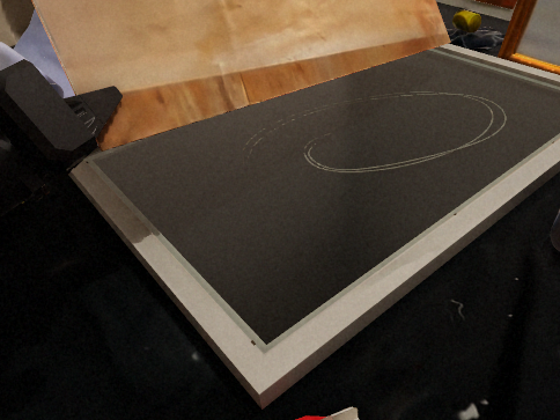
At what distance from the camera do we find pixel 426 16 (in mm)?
701

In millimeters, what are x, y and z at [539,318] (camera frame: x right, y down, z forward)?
(208, 87, 374)

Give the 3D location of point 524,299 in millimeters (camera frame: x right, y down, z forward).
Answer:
(205, 75, 393)

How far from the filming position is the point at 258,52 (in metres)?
0.492

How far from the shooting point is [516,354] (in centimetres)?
35.3

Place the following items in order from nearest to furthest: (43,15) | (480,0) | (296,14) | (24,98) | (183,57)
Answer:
(24,98)
(43,15)
(183,57)
(296,14)
(480,0)

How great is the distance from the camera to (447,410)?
13.08 inches

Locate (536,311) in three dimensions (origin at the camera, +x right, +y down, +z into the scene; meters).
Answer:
(0.208, 0.082, 0.379)

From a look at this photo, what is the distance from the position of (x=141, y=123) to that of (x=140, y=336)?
0.176 meters

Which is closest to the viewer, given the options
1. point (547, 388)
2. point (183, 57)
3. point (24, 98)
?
point (24, 98)

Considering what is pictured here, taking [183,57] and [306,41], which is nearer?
[183,57]

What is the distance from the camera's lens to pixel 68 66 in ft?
1.233

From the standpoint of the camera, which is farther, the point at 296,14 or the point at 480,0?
the point at 480,0

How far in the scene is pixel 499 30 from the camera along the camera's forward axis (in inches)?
35.07

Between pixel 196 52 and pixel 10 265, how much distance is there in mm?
278

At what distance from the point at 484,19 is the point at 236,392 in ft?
2.983

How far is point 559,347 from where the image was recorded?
1.176 feet

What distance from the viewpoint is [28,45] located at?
0.912m

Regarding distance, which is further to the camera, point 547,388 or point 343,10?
point 343,10

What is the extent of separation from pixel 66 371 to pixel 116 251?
0.441 feet

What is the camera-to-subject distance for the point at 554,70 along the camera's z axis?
695 mm

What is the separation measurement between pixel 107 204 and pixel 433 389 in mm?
370

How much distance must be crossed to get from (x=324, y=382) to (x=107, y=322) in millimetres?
189
